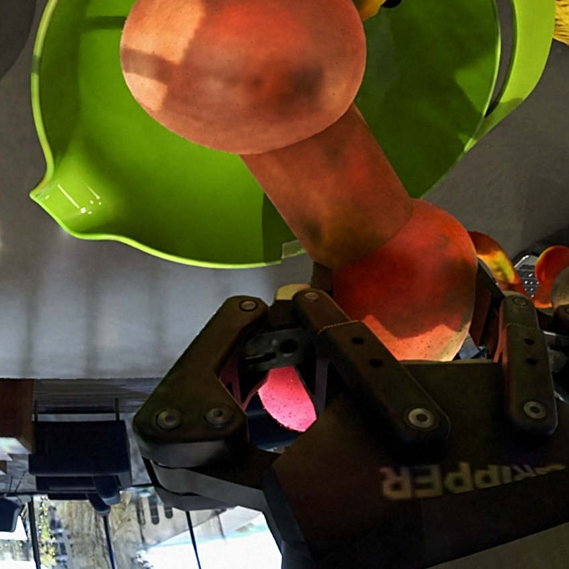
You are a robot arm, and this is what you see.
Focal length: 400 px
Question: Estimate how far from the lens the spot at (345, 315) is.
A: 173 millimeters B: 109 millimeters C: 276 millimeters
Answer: B

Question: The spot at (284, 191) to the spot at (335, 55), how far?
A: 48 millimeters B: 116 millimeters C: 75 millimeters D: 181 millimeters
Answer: A

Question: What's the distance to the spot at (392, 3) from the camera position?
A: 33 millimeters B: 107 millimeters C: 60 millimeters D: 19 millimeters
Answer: B

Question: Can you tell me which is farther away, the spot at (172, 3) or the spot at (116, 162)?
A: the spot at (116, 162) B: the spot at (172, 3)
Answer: A

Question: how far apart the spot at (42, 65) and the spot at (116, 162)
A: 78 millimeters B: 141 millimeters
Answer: A

